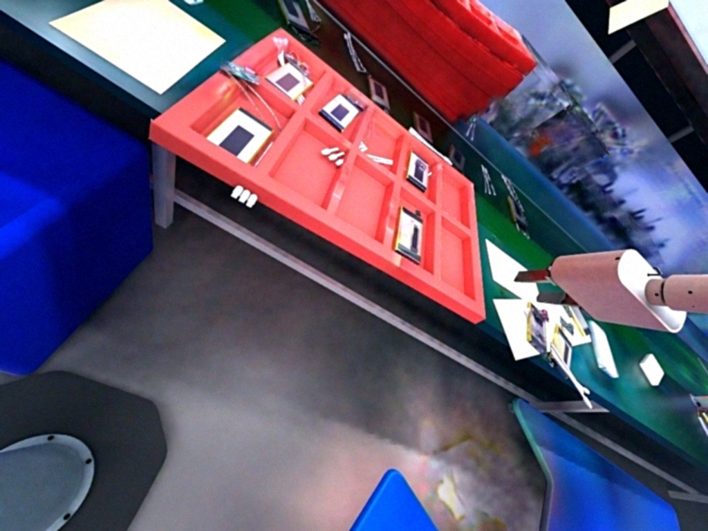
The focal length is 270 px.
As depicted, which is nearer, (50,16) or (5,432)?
(50,16)

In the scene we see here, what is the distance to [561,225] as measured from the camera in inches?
42.62

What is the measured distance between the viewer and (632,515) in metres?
1.017

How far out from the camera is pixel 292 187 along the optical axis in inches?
15.64

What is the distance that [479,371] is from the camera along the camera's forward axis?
4.442 feet

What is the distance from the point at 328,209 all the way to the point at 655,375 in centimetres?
118.5

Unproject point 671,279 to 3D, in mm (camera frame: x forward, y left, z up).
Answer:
(343, -404, -18)

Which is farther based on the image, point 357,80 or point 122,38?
point 357,80

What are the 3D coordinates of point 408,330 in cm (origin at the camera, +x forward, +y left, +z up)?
(120.6, -24.6, -29.0)

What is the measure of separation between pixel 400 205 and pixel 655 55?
0.743 metres

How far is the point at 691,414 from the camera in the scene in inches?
37.06

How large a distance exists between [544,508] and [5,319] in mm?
1398

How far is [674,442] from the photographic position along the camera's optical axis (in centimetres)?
75.7

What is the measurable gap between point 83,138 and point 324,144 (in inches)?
18.54

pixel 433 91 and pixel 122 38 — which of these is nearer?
pixel 122 38

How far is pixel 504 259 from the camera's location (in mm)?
669

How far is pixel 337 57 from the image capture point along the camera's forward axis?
0.657 m
